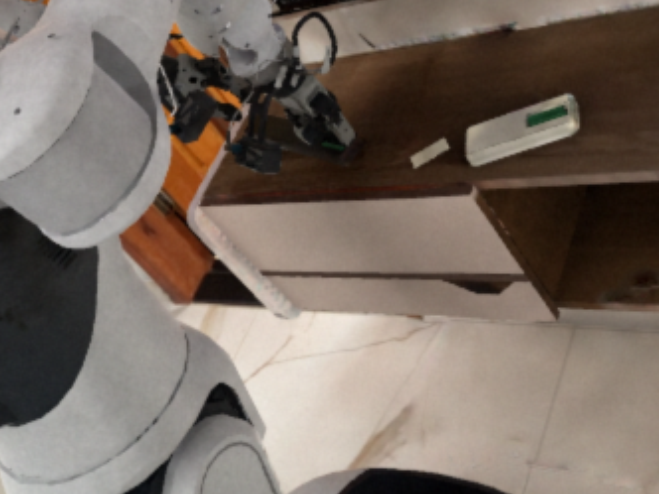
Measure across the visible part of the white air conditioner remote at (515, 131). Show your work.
Physical size ≈ 13.7 cm
Edges: (464, 149), (577, 111)
Apparent size = sqrt((577 - 464)^2 + (149 - 111)^2) = 119 px
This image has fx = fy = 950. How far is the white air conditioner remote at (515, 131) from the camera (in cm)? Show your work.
Distance = focal length * physical size / apparent size = 950 * 13.7 / 119 = 109.4 cm
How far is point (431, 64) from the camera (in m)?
1.338
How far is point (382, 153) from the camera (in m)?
1.264
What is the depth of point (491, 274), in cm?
124.9
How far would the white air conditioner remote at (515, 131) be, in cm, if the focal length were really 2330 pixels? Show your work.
Distance = focal length * physical size / apparent size = 2330 * 13.7 / 119 = 268.2 cm
